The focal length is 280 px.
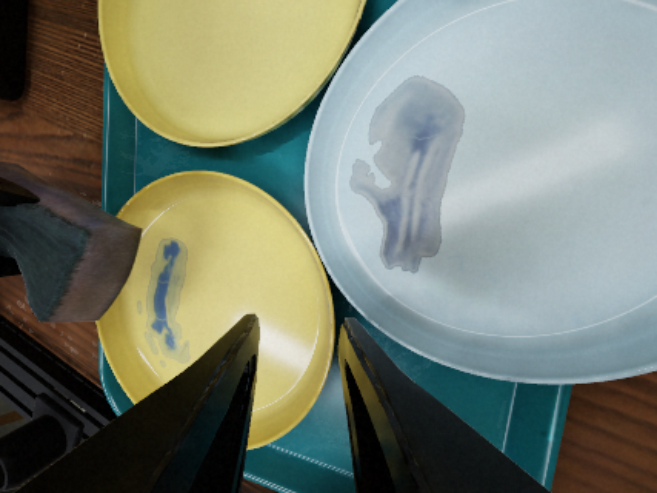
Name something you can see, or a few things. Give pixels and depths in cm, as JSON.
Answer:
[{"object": "dark green sponge", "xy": [70, 267], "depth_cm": 10.7}]

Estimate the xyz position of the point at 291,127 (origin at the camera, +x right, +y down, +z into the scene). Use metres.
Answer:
(-0.025, -0.076, 0.175)

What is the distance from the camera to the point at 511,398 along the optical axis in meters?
0.160

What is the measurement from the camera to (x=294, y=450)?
191mm

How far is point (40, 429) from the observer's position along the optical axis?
8.15 inches

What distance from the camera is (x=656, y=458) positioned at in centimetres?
15.1

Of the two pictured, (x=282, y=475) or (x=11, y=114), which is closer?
(x=282, y=475)

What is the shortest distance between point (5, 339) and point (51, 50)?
0.877ft

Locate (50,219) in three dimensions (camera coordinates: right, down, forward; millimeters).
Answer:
(-119, -12, 107)

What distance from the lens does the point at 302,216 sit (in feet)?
0.583

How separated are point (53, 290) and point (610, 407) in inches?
10.59

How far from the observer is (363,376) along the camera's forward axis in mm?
63

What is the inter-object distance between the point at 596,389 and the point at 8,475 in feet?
1.261

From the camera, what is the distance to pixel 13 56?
0.700 ft

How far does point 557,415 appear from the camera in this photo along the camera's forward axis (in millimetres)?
142

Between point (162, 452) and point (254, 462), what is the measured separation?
0.194 meters

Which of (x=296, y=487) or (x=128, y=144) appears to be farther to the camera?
(x=128, y=144)

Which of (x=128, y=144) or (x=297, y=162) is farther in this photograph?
(x=128, y=144)
